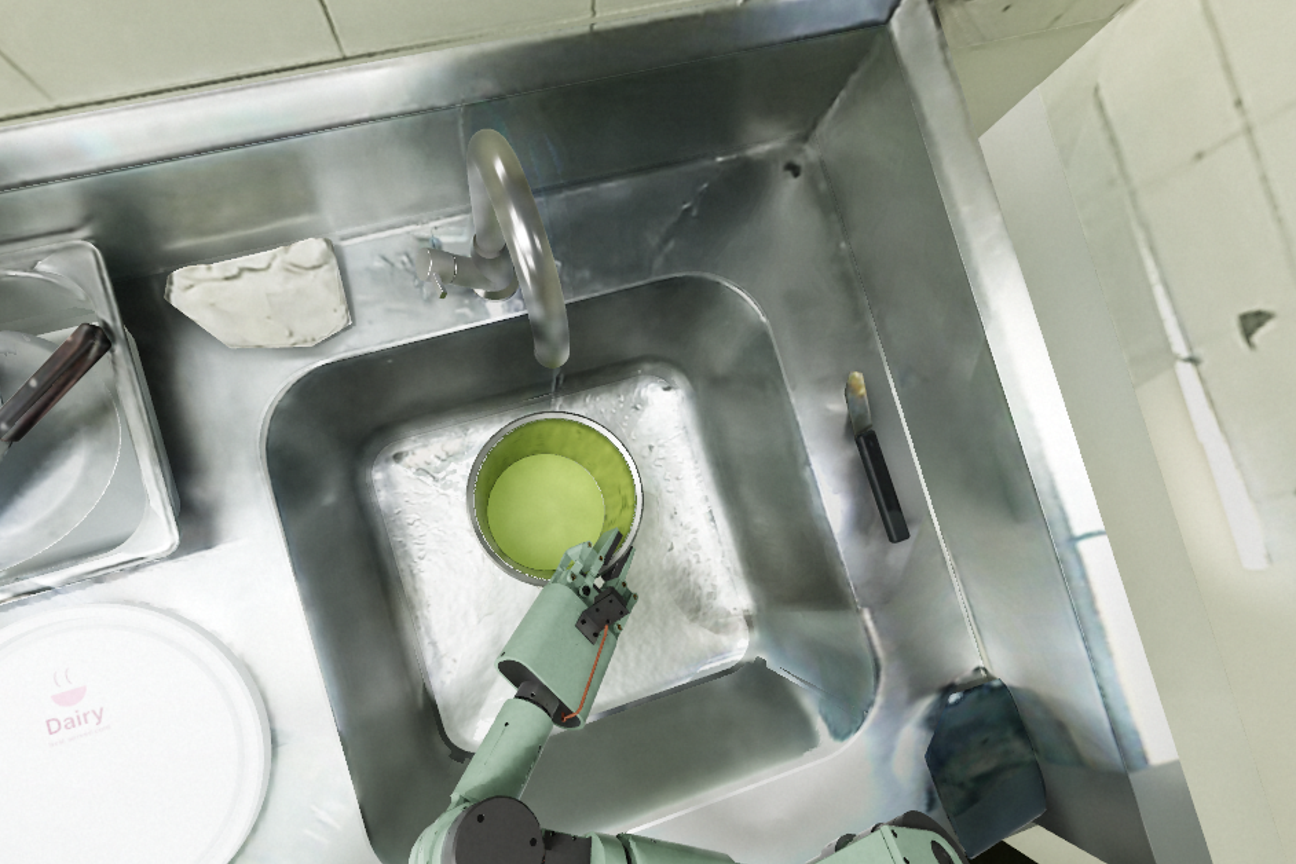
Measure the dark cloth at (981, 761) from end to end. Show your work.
Actual size ≈ 14.4 cm
Edge pixels: (956, 693), (1009, 835)
Size in the image = √((1009 - 956)² + (835 - 693)²) = 152 px
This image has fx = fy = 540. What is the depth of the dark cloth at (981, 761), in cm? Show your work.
Depth = focal length × actual size / size in the image = 540 × 14.4 / 152 = 51.2 cm
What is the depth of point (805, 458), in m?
0.562
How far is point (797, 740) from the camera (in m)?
0.583
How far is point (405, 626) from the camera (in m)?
0.737
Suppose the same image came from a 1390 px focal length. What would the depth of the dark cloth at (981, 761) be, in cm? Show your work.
Depth = focal length × actual size / size in the image = 1390 × 14.4 / 152 = 131.7 cm
